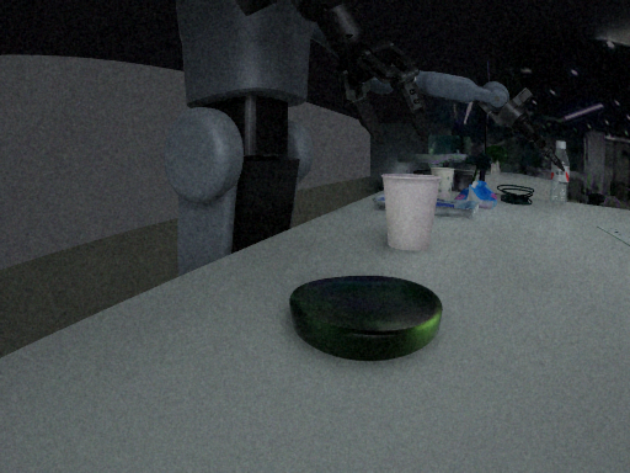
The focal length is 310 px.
The 3D distance between the dark shallow round container at (398, 328) and the coiled cable at (516, 196) comes to 33 in.
Ranking pixel (524, 434) and pixel (571, 317) by depth, the farther comes out as pixel (571, 317).
Ranking the clear plastic bottle at (561, 187) and the plain cup at (410, 233) by depth, the farther comes out as the clear plastic bottle.
